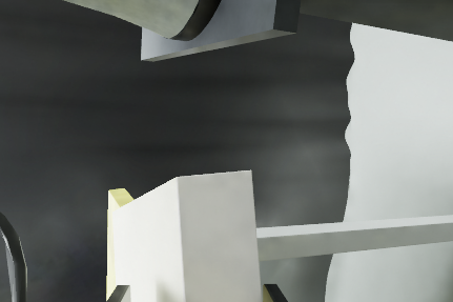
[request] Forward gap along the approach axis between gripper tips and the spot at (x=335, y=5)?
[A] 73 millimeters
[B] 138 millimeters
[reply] B
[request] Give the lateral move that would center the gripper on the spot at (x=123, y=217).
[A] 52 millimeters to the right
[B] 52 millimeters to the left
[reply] B
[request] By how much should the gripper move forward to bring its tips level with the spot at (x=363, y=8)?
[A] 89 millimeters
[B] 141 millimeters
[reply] B
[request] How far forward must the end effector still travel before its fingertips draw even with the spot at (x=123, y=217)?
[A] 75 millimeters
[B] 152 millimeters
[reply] A
